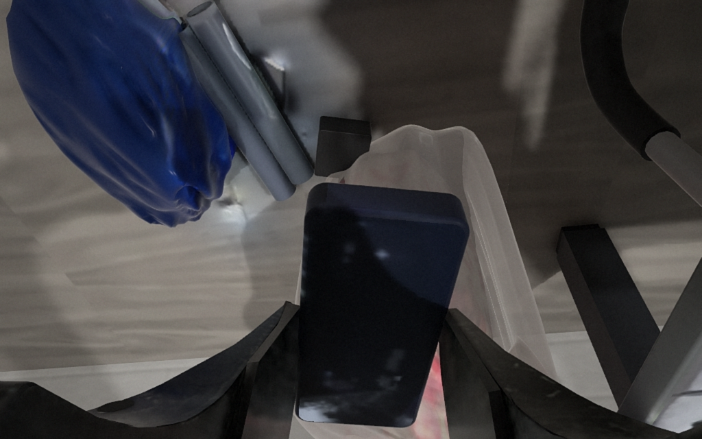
Guess how far the dark small case seen at (393, 252) is from the lens. (Unit: cm)
Answer: 12.1
Quick one: the small black box seen at (335, 151) or the blue plastic bag seen at (171, 132), which is farther out from the camera?
Answer: small black box
What distance is point (60, 58) from the camera at? (Unit: cm)
Answer: 30.7
In this picture, how far from the camera is point (439, 63)? (Unit: cm)
Answer: 39.1
Give the depth of point (655, 145) relative to the camera. (Unit: cm)
Answer: 29.9
Please report the distance between the lens and point (514, 214). (Unit: cm)
Answer: 50.6
